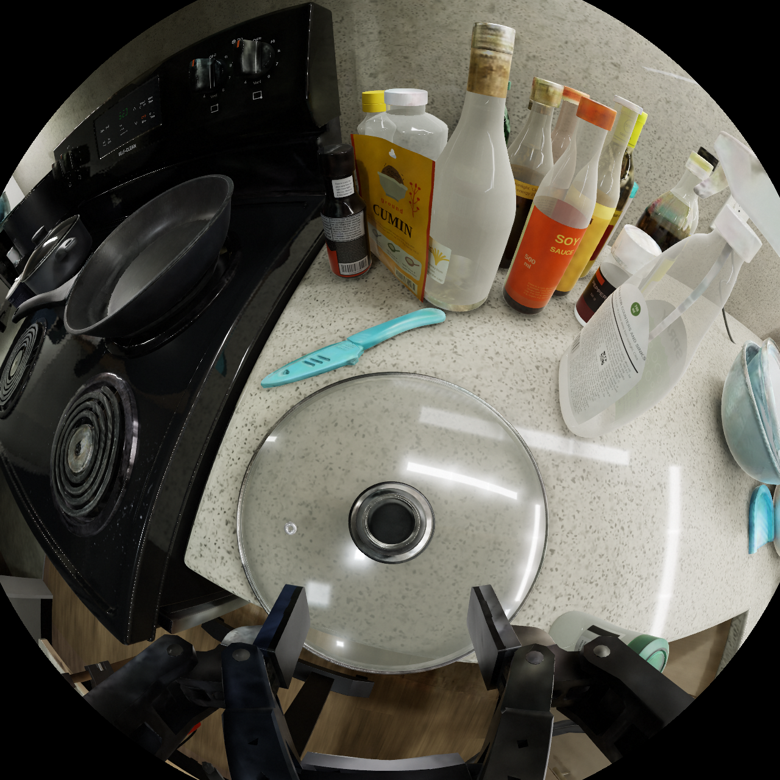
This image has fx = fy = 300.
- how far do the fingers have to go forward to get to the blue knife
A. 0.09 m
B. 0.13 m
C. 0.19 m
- C
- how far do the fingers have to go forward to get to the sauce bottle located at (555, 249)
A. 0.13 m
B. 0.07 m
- A
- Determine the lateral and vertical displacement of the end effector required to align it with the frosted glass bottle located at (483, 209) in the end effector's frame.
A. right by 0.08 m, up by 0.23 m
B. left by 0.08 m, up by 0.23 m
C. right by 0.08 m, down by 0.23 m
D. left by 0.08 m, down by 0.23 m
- A
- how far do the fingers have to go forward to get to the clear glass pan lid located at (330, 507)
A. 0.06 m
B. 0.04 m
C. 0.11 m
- C
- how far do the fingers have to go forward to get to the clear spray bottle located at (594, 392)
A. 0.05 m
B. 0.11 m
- B
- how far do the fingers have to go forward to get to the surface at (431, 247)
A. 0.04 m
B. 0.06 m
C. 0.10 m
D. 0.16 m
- D
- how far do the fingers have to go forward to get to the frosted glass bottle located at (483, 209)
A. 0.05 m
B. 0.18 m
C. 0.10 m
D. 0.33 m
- C
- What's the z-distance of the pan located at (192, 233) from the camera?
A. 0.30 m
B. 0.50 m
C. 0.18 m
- A
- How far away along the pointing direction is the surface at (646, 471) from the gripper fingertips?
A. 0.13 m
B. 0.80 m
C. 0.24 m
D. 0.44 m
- A
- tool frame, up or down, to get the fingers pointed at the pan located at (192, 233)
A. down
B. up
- B
